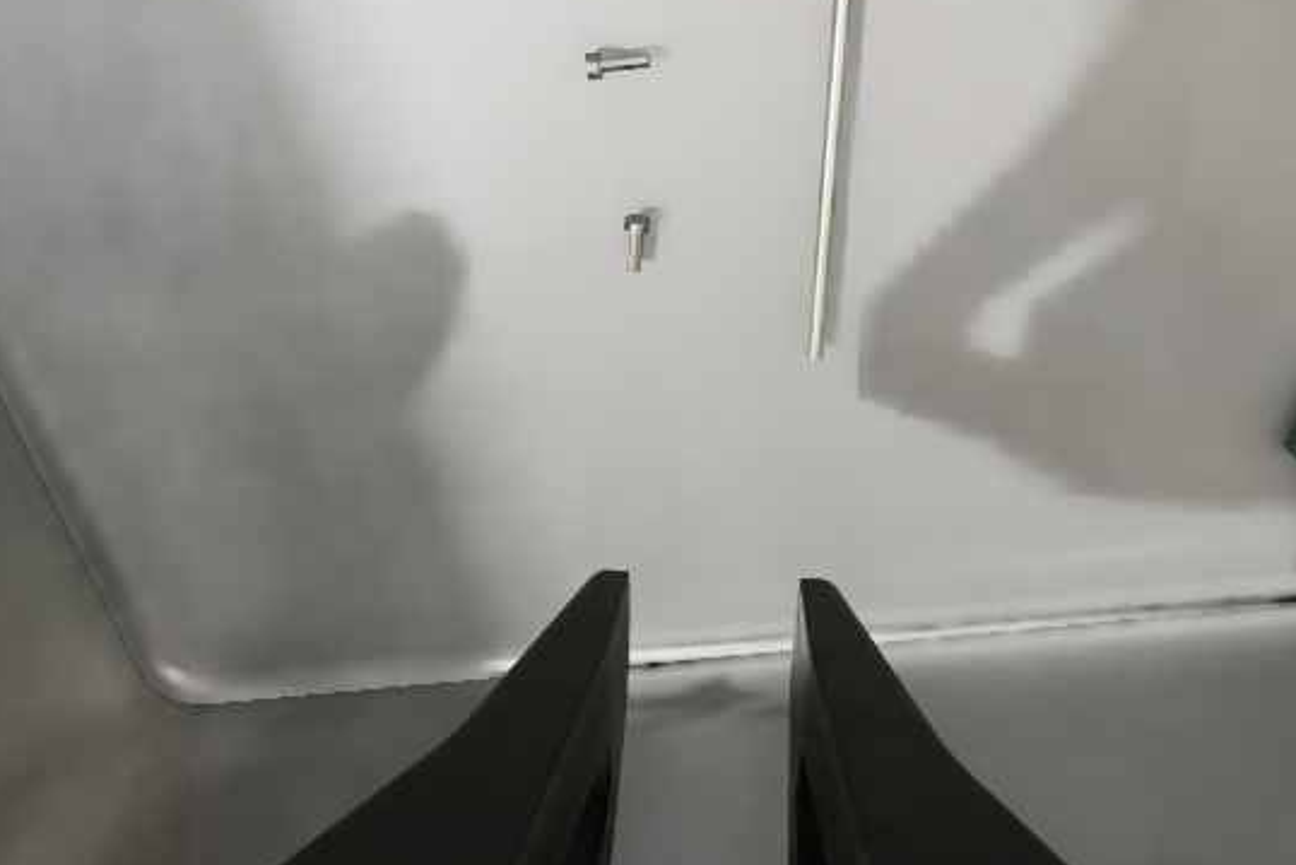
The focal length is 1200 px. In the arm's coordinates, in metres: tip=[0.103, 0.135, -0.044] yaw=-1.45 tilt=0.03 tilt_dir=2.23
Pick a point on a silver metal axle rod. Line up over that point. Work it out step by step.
Silver metal axle rod: pixel (839, 71)
Where the gripper would land: (732, 397)
Error right in the picture ≈ 0.009 m
Error up in the picture ≈ 0.043 m
Picture right, in the arm's axes = (cos(yaw), sin(yaw)) = (cos(-1.45), sin(-1.45)) = (0.121, -0.993)
Picture up, in the arm's axes = (-sin(yaw), cos(yaw)) = (0.993, 0.121)
Move = error right * picture right + error up * picture up = 0.009 * (0.121, -0.993) + 0.043 * (0.993, 0.121) = (0.044, -0.004) m
Goal = tip + move = (0.103, 0.135) + (0.044, -0.004) = (0.147, 0.131) m
Length of the move = sqrt(0.044^2 + (-0.004)^2) = 0.044 m
Lined up already (within 0.02 m)? 0.044 >= 0.02, so no
